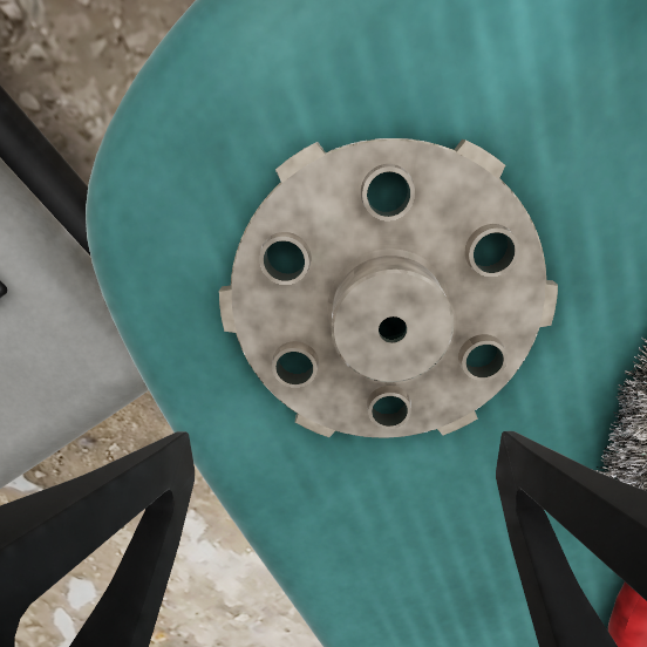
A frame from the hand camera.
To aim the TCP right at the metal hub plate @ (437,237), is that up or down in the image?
Up.

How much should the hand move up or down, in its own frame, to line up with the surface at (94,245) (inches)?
1.2 inches up.

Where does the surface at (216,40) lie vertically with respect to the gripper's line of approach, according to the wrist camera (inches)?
3.9 inches up.

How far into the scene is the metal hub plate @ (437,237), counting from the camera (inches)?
7.0 inches.

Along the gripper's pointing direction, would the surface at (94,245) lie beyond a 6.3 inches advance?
No.

